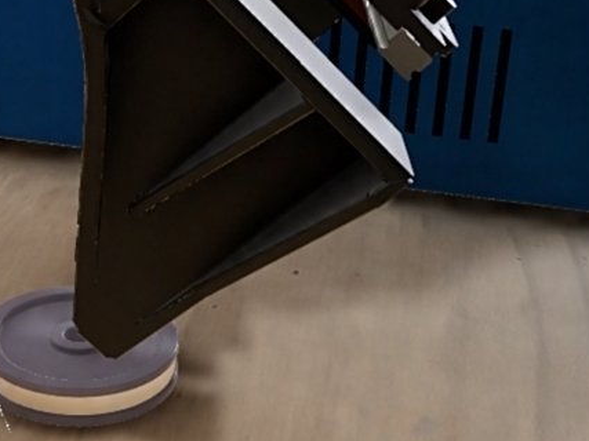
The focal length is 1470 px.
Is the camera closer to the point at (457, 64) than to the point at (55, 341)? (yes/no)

No

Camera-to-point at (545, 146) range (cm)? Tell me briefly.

It's 43.5 centimetres away.

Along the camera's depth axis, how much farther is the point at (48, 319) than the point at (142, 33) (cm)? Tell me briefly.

Approximately 8.5 centimetres.

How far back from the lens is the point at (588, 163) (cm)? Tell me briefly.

About 43.6 centimetres from the camera.

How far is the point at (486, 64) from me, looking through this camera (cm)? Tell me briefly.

It's about 42.7 centimetres away.

